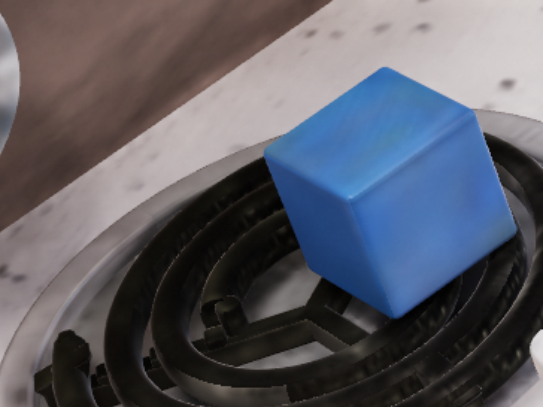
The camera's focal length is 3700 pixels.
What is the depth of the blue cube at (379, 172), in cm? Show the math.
Actual span ≈ 4.0 cm
Edge pixels: (331, 102), (453, 278)
Span in the image = √((453 - 331)² + (278 - 102)²) = 214 px
Distance = focal length · actual span / span in the image = 3700 · 4.0 / 214 = 69.2 cm
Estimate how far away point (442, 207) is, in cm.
67.6
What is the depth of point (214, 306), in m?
0.708
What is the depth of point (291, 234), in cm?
72.0
